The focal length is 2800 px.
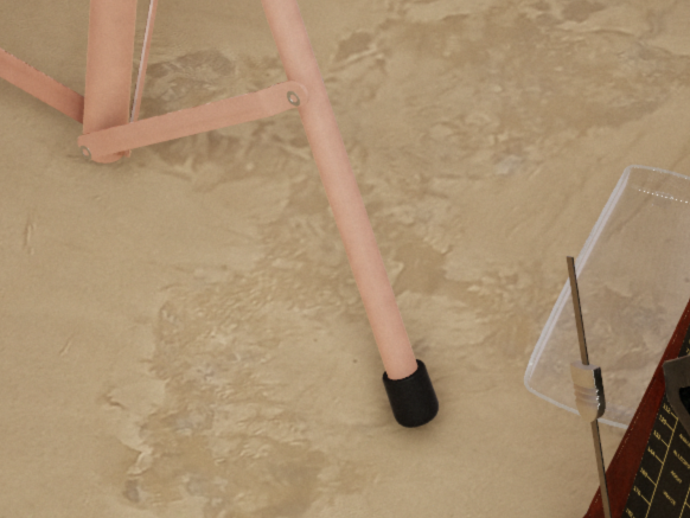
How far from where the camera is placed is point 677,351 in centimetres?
95.2

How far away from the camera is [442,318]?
118.3 centimetres

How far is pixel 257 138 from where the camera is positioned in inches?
48.91

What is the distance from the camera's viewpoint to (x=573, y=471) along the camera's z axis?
1.135 m

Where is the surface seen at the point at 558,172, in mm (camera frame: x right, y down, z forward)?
(95, -39, 1249)

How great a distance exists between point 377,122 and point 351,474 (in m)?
0.201

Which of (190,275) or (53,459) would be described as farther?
(190,275)

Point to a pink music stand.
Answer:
(93,108)

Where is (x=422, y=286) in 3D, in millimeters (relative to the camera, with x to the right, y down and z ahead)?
(33, 12, 1194)

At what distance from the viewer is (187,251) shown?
1.192 metres

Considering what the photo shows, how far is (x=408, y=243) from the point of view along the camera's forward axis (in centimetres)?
121.0

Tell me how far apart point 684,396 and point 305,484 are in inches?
8.77

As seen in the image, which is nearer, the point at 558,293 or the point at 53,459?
the point at 53,459

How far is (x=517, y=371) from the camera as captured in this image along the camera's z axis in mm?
1168

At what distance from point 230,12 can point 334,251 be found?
15.3cm

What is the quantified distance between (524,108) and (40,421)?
287mm

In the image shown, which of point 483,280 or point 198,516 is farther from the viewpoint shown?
point 483,280

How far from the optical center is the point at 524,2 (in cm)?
132.3
